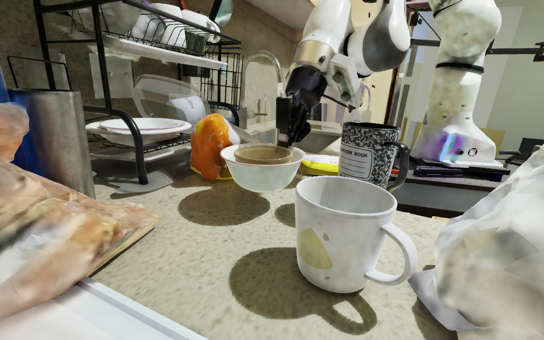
I'd like the distance from the camera to the surface at column 528, row 282.
19.0 cm

Please determine how far apart the tall speckled mug at column 365, row 152 and the white bowl at column 260, row 175 are.
16.2 cm

How far is the tall speckled mug at column 365, row 152 from where the picture was taken?
38.6 cm

Figure out whether the white mug at column 331, row 230 or the white bowl at column 260, row 175 is nearer the camera.
The white mug

Compute the depth of the surface at column 221, row 280 in camera coordinates.
28.7 cm

160 cm: is the surface at column 258, row 5 farther than that from the camera?
No

